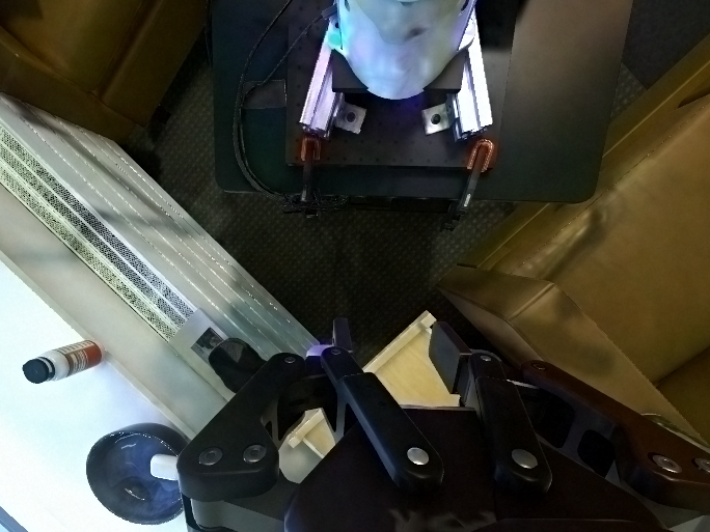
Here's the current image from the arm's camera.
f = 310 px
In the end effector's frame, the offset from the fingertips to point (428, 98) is 11 cm to the right, 20 cm up and 37 cm forward.
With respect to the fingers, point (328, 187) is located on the left.
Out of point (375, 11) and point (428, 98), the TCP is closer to point (375, 11).
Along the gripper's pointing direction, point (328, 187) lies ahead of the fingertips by 39 cm.
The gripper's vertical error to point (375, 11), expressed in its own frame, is 24 cm up.
